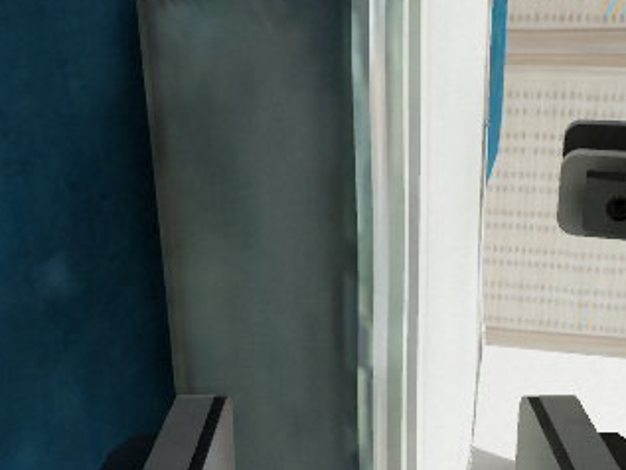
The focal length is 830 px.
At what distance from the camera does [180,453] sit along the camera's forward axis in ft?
0.319

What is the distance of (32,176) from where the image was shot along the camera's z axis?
0.410ft

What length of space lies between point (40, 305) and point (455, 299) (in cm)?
8.3

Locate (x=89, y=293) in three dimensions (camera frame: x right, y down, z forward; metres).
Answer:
(-0.037, 0.010, 0.143)

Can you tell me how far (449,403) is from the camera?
0.570 ft

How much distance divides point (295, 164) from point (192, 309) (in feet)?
0.142

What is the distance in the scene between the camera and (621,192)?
0.199 meters

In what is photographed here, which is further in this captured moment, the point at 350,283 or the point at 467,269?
the point at 467,269

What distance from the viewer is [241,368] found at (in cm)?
15.5

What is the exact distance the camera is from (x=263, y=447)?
0.516ft

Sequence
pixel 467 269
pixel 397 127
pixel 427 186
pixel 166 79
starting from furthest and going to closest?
pixel 467 269
pixel 166 79
pixel 427 186
pixel 397 127

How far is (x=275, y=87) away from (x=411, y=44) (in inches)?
1.06

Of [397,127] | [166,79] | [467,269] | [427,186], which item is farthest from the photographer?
[467,269]

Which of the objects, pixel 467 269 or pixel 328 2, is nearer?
pixel 328 2

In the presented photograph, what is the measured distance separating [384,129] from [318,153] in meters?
0.027

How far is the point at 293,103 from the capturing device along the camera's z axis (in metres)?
0.127

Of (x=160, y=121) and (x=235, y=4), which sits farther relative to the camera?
(x=160, y=121)

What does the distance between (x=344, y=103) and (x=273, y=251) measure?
0.031 metres

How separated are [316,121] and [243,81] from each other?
16mm

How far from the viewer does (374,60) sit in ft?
0.315

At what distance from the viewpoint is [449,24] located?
0.134 meters

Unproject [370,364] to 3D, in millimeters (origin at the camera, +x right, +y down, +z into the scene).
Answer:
(7, 17, 108)

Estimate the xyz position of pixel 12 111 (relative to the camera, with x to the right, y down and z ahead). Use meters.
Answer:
(-0.042, -0.017, 0.119)
